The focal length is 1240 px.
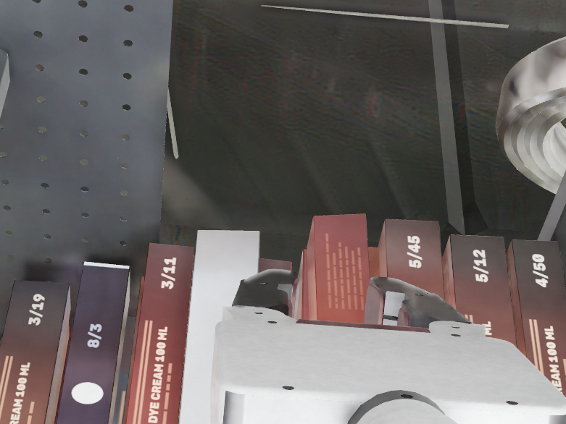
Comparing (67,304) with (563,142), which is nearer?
(67,304)

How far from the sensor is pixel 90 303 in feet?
3.115

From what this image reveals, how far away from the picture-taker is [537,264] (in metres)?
0.893

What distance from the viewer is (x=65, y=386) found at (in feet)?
2.946

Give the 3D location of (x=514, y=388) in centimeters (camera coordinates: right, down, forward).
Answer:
(10.3, 7.9, 55.2)

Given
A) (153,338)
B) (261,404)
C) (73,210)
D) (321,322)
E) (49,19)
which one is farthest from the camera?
(73,210)

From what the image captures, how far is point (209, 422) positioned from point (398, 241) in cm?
19.6

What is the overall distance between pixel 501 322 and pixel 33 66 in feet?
1.190

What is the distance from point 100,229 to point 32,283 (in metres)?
0.070

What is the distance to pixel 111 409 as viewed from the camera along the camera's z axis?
90.9cm

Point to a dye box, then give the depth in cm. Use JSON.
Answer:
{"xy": [169, 336], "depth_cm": 88.0}

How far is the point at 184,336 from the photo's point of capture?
88.2 centimetres

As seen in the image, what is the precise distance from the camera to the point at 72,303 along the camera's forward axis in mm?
1031

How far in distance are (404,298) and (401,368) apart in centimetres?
19.6

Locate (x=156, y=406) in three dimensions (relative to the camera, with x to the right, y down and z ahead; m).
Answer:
(-0.085, 0.132, 0.841)

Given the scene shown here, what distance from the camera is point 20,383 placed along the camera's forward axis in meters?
0.908

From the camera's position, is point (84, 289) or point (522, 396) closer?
point (522, 396)

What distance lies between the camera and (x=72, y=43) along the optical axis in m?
0.823
